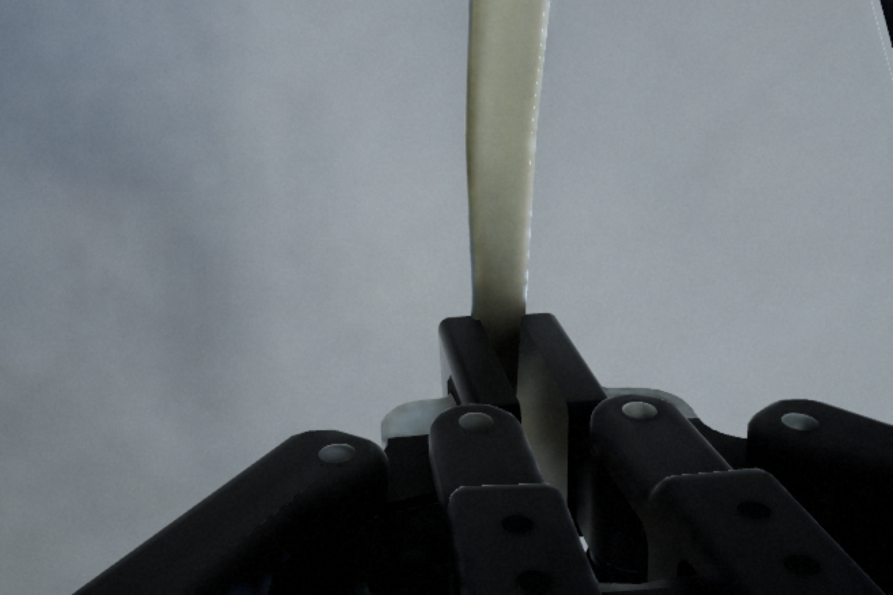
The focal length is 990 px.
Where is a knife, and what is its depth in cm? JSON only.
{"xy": [500, 263], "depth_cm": 15.9}
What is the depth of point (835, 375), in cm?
27.9
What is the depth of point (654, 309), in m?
0.263
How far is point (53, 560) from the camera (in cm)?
28.9
